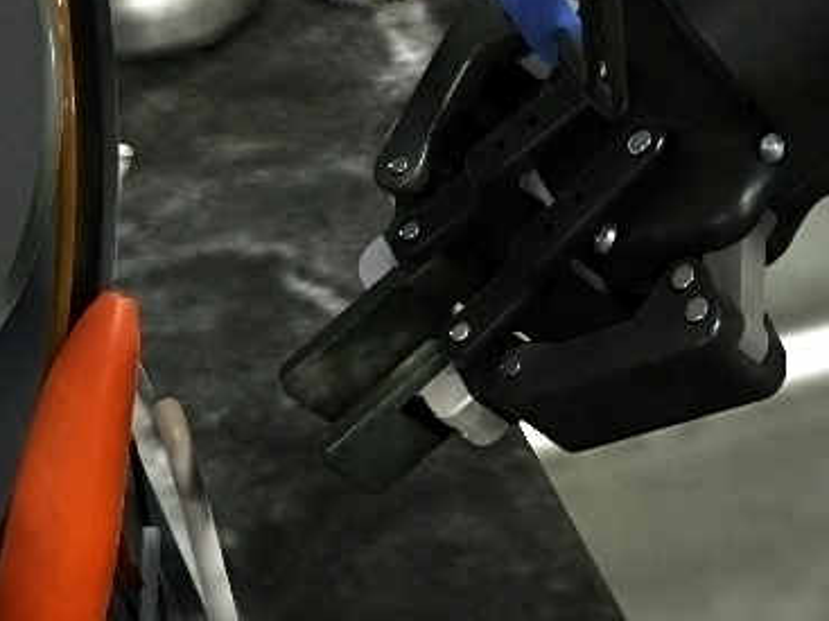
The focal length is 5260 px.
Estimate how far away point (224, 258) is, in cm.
145.3
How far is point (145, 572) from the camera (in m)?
1.186
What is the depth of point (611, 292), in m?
1.154
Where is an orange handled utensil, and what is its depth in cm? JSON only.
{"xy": [75, 574], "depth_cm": 115.9}
